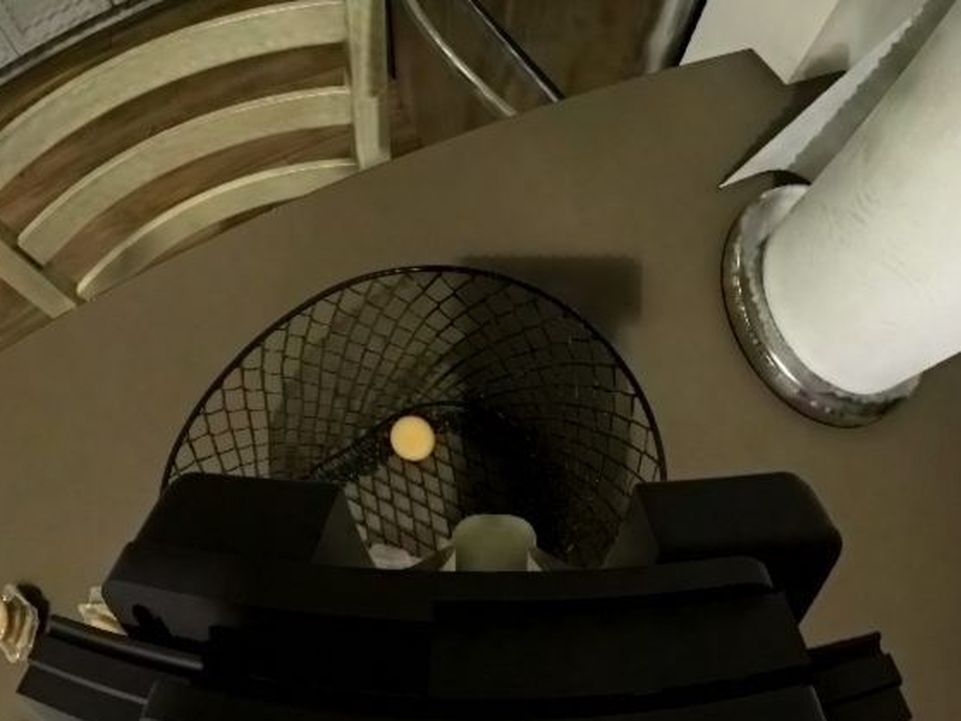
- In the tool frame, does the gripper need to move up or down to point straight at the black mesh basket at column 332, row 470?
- Go down.
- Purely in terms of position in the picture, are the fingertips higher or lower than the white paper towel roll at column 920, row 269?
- In the picture, the fingertips appear lower than the white paper towel roll at column 920, row 269.
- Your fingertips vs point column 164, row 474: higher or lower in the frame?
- The fingertips are lower in the frame.
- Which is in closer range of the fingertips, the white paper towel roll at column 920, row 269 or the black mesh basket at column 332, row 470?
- The nearer one: the black mesh basket.
